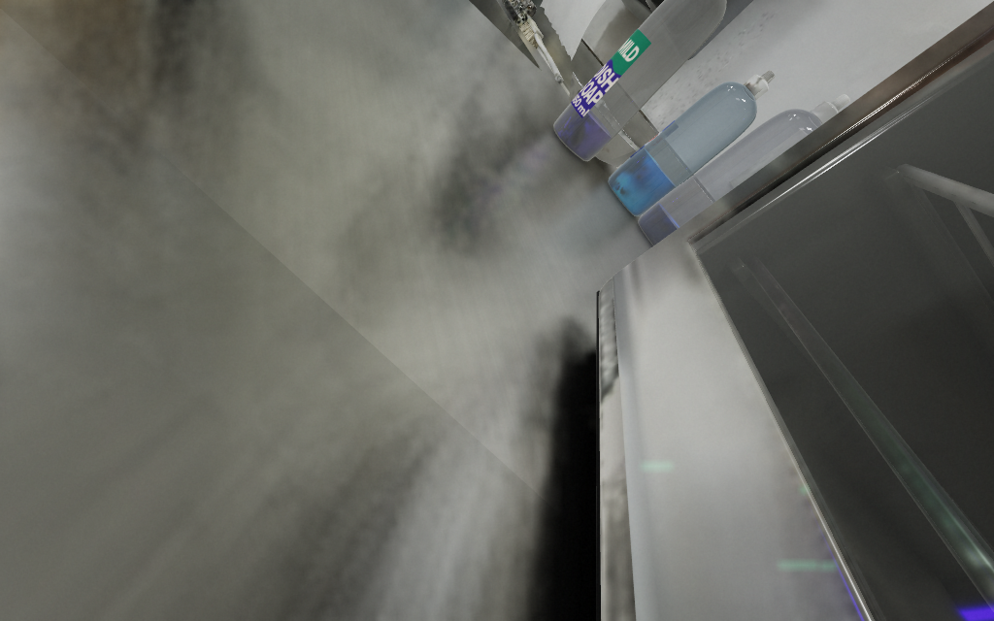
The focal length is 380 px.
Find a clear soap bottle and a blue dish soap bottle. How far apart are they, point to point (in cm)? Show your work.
Clear soap bottle: pixel (594, 118), depth ≈ 52.0 cm
Blue dish soap bottle: pixel (639, 182), depth ≈ 57.9 cm
Difference in the image plane ≈ 10.6 cm
Depth difference = 57.9 − 52.0 = 5.9 cm
Total distance = √(difference in the image plane² + depth difference²) = √(10.6² + 5.9²) = 12.1 cm
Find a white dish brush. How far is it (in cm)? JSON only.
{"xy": [528, 30], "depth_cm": 103.6}
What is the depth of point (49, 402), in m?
0.070
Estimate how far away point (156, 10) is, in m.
0.145
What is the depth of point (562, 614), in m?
0.118
